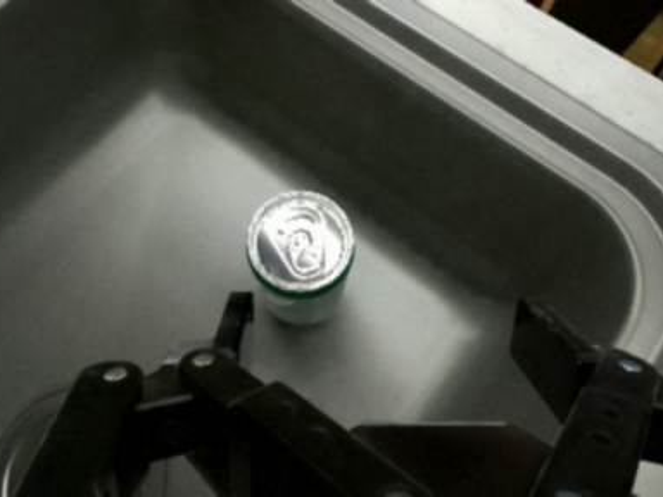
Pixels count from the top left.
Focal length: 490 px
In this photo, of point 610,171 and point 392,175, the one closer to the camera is point 610,171.
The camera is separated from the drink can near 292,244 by 25 centimetres.
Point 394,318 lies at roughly 34 centimetres from the camera.
